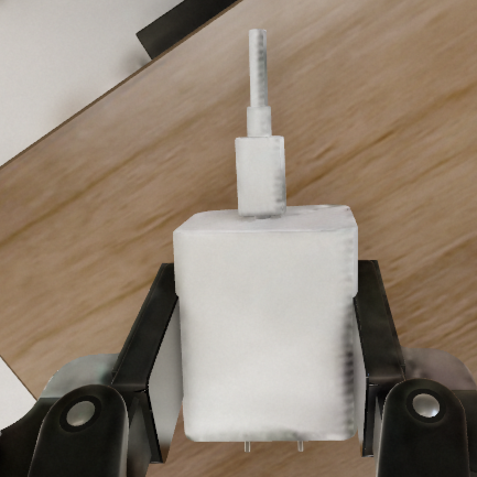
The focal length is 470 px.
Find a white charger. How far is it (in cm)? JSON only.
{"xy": [252, 364], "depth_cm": 10.0}
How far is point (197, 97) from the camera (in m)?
0.151
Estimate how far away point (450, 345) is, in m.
0.165
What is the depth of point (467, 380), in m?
0.081
